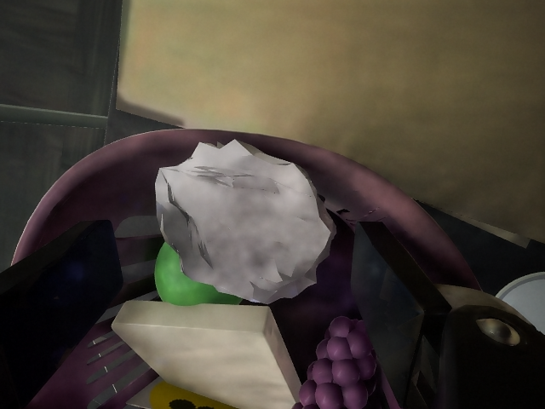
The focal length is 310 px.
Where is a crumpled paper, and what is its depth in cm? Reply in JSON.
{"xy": [243, 216], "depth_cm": 8.1}
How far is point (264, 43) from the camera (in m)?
0.15
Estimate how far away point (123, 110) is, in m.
0.18
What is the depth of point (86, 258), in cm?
7.1
